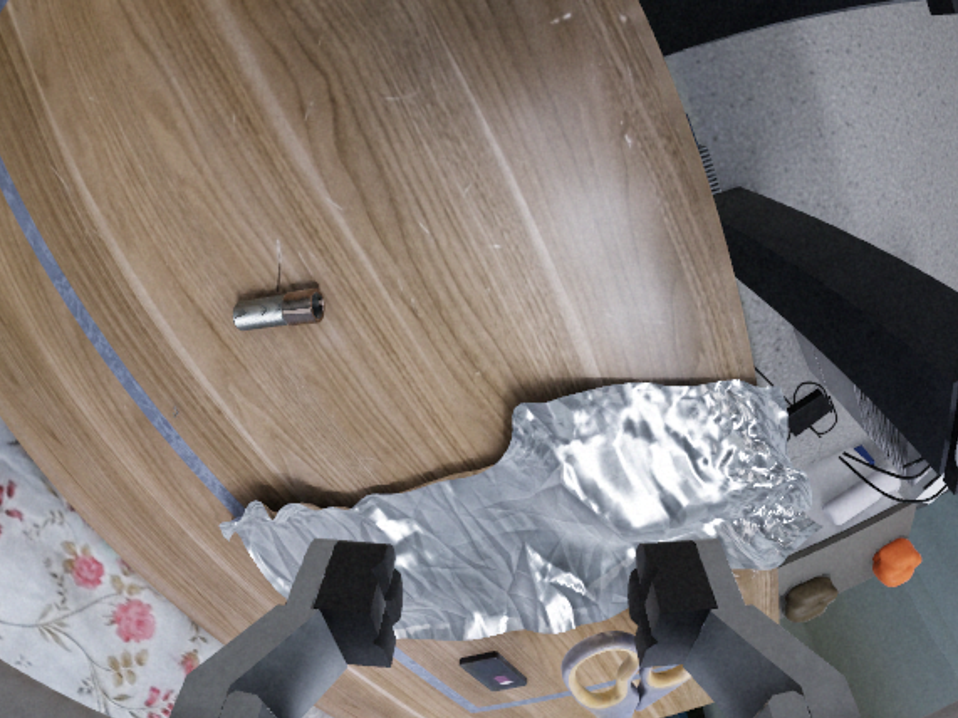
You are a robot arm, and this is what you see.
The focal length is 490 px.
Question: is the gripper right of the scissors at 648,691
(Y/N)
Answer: N

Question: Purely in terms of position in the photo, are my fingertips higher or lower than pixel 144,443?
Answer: lower

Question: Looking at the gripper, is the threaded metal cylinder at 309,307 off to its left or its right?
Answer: left

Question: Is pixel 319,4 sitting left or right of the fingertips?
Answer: left

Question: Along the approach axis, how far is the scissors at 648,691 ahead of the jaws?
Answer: 6 centimeters

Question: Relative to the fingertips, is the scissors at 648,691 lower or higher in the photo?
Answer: lower

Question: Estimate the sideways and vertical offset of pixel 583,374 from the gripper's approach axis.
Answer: 5 centimeters to the right and 9 centimeters down

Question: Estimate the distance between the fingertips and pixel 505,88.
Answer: 26 centimeters

